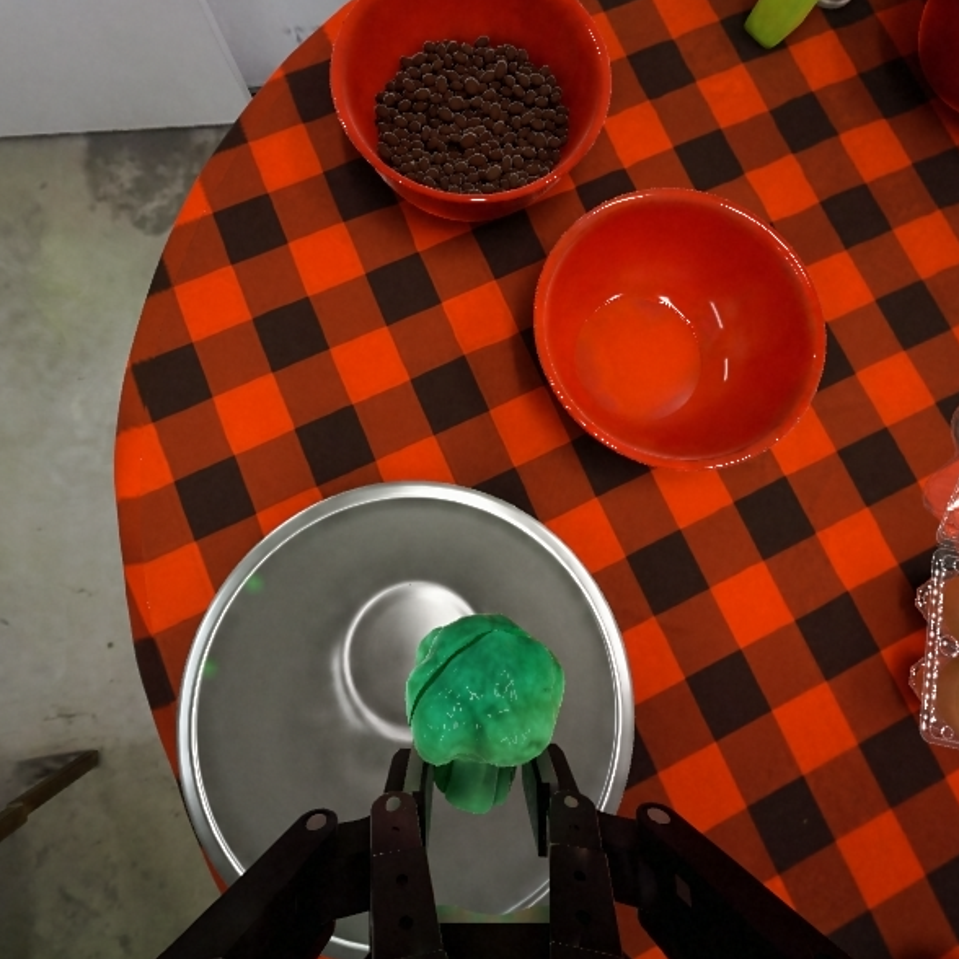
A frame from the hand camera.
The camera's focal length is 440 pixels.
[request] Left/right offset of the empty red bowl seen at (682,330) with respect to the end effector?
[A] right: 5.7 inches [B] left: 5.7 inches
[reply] A
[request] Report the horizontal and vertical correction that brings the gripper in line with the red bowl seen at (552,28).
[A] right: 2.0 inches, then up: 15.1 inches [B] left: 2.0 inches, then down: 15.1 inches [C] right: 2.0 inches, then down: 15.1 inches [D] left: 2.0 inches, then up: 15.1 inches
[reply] A
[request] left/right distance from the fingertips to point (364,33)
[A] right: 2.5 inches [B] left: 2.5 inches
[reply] B
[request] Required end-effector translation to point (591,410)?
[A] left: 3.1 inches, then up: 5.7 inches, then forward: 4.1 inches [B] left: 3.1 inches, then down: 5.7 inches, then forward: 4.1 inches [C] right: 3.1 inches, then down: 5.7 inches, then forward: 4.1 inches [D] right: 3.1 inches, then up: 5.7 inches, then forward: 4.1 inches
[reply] D
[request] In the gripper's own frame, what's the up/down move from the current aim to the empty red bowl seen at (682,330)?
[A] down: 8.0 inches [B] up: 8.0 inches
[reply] B
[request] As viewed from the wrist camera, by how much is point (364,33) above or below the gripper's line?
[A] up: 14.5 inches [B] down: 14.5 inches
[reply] A
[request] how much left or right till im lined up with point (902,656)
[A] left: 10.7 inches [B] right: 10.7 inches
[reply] B
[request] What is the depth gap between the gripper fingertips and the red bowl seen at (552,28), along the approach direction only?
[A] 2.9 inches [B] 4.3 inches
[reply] A
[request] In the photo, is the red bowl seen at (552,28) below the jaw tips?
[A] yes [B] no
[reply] B
